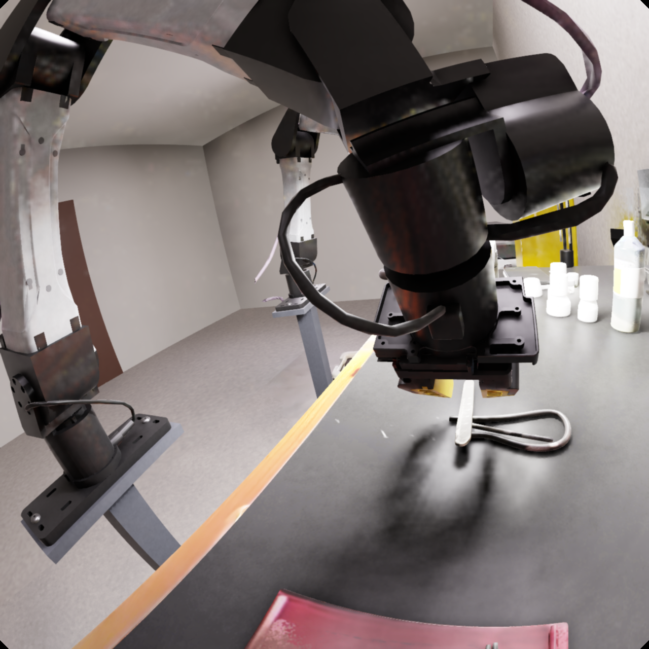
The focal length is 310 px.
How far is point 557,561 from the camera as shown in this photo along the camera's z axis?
0.098 metres

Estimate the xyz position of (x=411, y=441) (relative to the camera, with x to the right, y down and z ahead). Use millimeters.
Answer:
(70, 94, 232)

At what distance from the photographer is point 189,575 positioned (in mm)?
139

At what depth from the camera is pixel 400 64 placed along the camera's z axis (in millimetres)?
76

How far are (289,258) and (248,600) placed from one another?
180 mm

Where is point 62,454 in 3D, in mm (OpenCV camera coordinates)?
(-232, 115, 190)

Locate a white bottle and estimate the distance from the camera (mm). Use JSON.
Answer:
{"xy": [562, 303], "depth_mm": 360}

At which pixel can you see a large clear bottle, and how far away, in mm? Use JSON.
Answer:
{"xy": [633, 292], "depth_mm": 250}

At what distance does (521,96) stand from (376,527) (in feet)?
0.784

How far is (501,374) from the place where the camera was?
152 millimetres

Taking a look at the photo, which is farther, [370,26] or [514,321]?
[514,321]

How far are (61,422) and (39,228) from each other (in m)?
0.161

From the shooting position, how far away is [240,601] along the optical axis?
12.2cm

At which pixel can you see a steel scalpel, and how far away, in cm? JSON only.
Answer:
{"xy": [468, 392], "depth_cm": 26.1}

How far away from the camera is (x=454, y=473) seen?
0.616 feet

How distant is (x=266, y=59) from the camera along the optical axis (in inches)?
3.33

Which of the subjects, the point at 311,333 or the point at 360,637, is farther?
the point at 311,333

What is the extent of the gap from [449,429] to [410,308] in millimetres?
140

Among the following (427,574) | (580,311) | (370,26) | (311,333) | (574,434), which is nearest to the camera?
(370,26)

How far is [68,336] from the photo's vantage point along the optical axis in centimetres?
18.8
